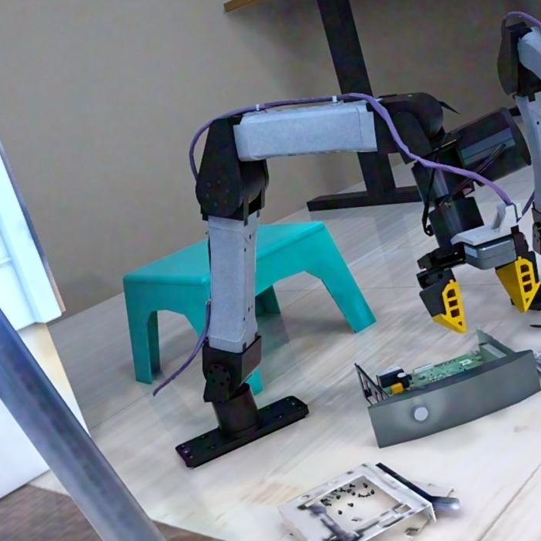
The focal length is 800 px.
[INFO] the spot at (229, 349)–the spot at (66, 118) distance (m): 1.4
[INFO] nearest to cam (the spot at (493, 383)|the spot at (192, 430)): spot at (493, 383)
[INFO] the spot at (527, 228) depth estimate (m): 1.8
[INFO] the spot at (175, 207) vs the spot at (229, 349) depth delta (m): 1.4
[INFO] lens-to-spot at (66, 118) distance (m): 2.3
